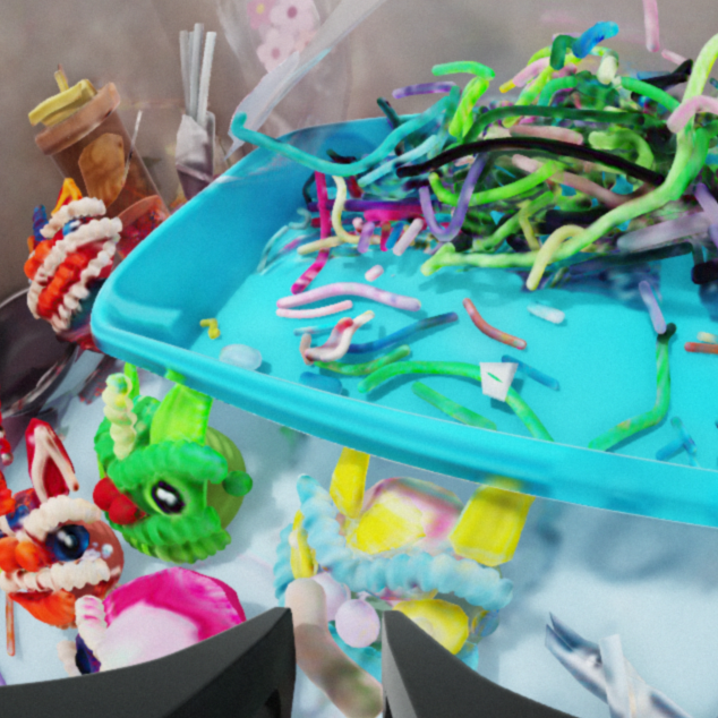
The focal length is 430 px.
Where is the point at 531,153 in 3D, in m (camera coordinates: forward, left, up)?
(0.180, -0.084, 0.099)

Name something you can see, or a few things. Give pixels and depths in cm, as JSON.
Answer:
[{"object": "red-orange pipe cleaner offcut", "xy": [492, 333], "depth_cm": 19.9}, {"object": "clear plastic bag", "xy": [308, 75], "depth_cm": 34.0}, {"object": "crooked green pipe cleaner offcut", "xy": [642, 418], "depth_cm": 14.4}]

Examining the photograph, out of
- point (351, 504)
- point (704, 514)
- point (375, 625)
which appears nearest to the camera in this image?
point (704, 514)

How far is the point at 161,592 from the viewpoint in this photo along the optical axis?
125 mm

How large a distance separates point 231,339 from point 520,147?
19.5 centimetres

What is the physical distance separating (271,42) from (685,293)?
39.8cm

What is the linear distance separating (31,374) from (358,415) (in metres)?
0.336

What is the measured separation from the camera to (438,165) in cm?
19.6

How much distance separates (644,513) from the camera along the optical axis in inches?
3.28

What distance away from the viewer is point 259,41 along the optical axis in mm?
328

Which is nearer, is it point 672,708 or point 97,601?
point 672,708

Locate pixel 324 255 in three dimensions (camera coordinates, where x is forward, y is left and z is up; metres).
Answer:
(0.281, 0.023, 0.069)

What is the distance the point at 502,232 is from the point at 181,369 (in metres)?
0.170

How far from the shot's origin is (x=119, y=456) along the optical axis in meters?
0.160

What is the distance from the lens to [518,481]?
0.099 metres

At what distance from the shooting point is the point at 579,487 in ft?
0.298

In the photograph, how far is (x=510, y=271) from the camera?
229mm

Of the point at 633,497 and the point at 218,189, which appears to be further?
the point at 218,189
